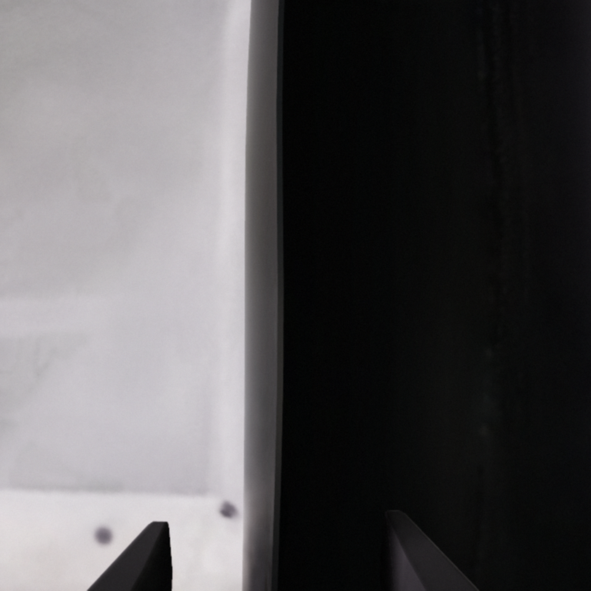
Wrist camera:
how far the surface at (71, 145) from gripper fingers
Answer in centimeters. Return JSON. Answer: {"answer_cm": 16.3}
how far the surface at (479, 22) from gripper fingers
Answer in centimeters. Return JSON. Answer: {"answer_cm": 16.2}
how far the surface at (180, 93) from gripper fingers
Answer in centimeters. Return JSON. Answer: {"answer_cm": 15.4}
